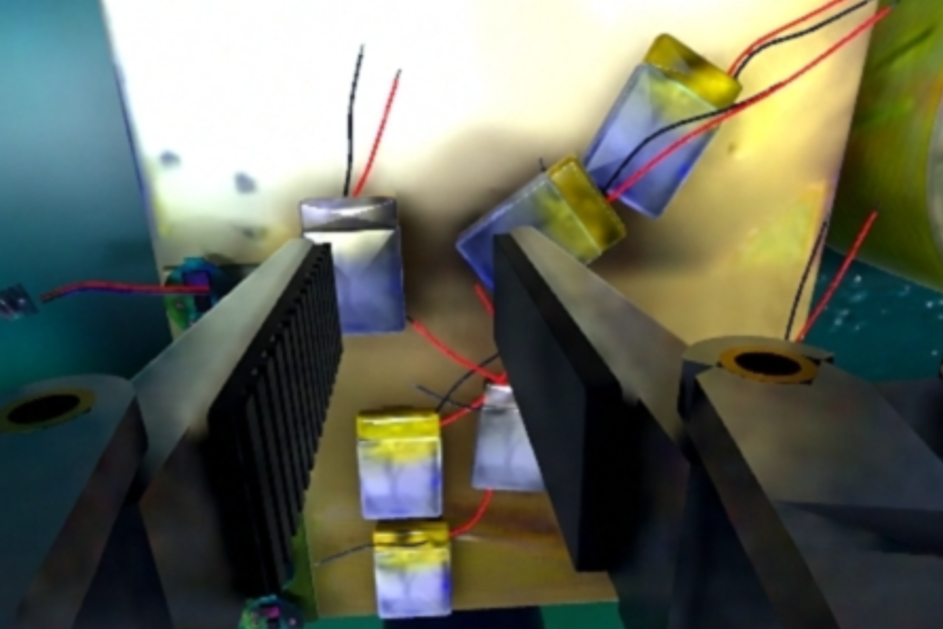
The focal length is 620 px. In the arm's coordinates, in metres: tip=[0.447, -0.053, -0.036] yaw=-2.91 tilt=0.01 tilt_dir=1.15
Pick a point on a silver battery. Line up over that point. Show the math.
Silver battery: at (399, 551)
Going straight down, the gripper lands at: (415, 260)
Offset right in the image ≈ -0.008 m
Offset up in the image ≈ -0.075 m
Image right, in the arm's axes = (cos(yaw), sin(yaw)) = (cos(-2.91), sin(-2.91)) = (-0.973, -0.230)
Image up, in the arm's axes = (-sin(yaw), cos(yaw)) = (0.230, -0.973)
Move = offset right × image right + offset up × image up = -0.008 × (-0.973, -0.230) + (-0.075) × (0.230, -0.973) = (-0.009, 0.075) m
New position = tip + move = (0.447, -0.053) + (-0.009, 0.075) = (0.438, 0.022) m
Length of the move = √((-0.009)² + 0.075²) = 0.076 m
Already lined up (within 0.02 m)? 0.076 ≥ 0.02, so no
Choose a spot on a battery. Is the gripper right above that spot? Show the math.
Battery: at (368, 298)
Going straight down, the gripper lands at: (415, 260)
Offset right in the image ≈ -0.011 m
Offset up in the image ≈ -0.007 m
Image right, in the arm's axes = (cos(yaw), sin(yaw)) = (cos(-2.91), sin(-2.91)) = (-0.973, -0.230)
Image up, in the arm's axes = (-sin(yaw), cos(yaw)) = (0.230, -0.973)
Move = offset right × image right + offset up × image up = -0.011 × (-0.973, -0.230) + (-0.007) × (0.230, -0.973) = (0.009, 0.009) m
New position = tip + move = (0.447, -0.053) + (0.009, 0.009) = (0.456, -0.044) m
Length of the move = √(0.009² + 0.009²) = 0.013 m
Lined up (within 0.02 m)? 0.013 < 0.02, so yes
